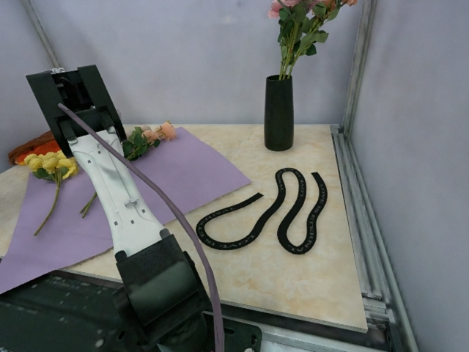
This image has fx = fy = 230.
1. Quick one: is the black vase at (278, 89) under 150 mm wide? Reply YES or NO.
YES.
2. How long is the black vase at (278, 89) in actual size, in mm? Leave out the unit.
225
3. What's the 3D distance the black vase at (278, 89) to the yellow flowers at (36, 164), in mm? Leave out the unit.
818
